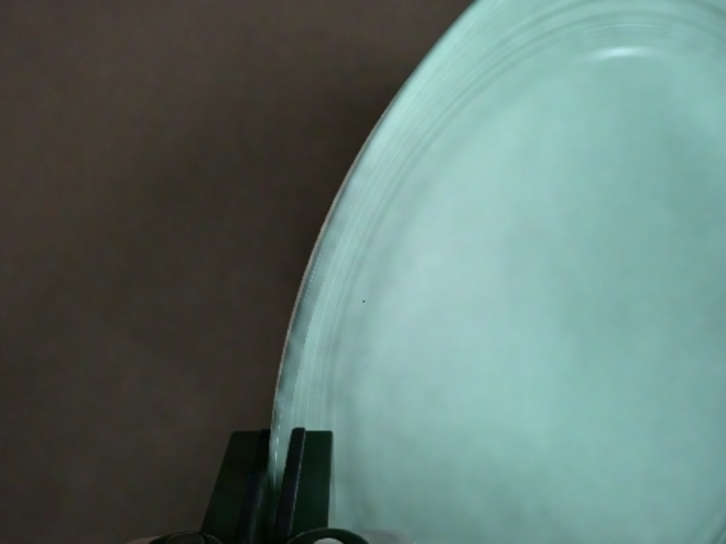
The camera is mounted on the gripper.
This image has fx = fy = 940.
Work out how far the spot at (694, 238) is from the camera's viewpoint. No need to be exact. 22cm from the camera.
Can you tell how far the spot at (397, 173) is from the camera? No need to be exact. Looks like 17cm.
depth from camera for the spot at (540, 150)
No need to be exact. About 19cm from the camera.
Is the separation between the spot at (61, 245) and the camera under 30cm? Answer yes or no. yes
Depth reading at the spot at (525, 173)? No need to be exact. 19cm from the camera.
Using depth, how far is the spot at (397, 173) from the spot at (61, 245)? No need to be exact. Best guess: 7cm.
